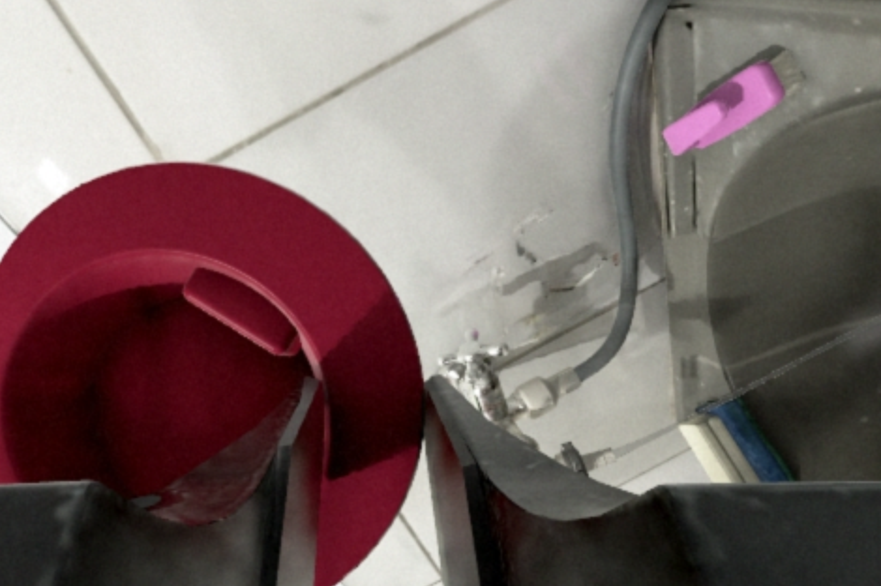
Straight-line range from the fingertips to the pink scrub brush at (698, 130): 35 cm.
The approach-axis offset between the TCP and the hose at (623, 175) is 31 cm.
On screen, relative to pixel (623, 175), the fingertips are lower.
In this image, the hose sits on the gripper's right.
